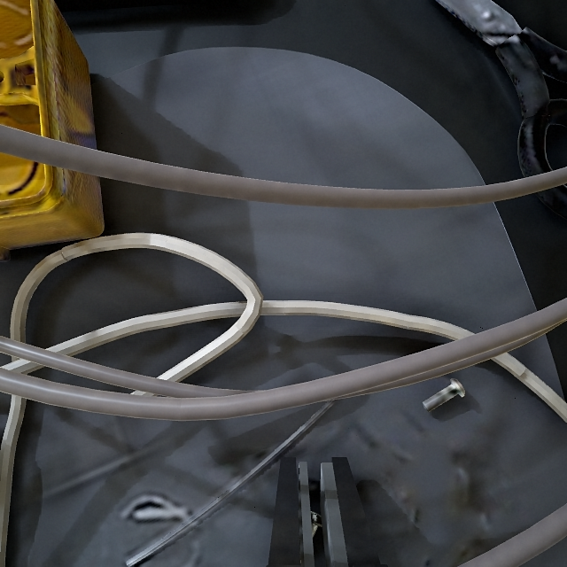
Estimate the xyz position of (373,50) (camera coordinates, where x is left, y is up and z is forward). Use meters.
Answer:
(-0.029, 0.075, 0.171)

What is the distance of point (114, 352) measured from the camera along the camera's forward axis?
0.156m

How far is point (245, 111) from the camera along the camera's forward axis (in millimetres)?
167

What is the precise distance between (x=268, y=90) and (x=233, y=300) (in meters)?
0.067

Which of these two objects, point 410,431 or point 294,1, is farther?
point 294,1

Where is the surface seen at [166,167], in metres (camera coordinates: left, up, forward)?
(0.014, 0.014, 0.065)

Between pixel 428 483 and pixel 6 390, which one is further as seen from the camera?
pixel 428 483

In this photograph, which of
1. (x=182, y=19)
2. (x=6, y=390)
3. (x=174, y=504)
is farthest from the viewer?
(x=182, y=19)

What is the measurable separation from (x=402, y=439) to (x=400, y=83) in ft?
0.360

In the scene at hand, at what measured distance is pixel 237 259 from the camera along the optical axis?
6.28 inches

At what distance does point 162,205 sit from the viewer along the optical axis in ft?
0.532

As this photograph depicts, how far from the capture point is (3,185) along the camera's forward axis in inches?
6.29

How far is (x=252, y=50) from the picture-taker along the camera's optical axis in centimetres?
17.0

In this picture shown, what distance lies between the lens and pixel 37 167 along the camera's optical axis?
160 millimetres

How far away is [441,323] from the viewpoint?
0.480 ft

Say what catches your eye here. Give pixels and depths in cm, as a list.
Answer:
- grey wire coil [97,401]: 7.2 cm
- scissors [524,67]: 16.0 cm
- metal screw [428,404]: 14.8 cm

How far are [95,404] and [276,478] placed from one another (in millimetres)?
90

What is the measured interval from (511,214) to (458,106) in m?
0.038
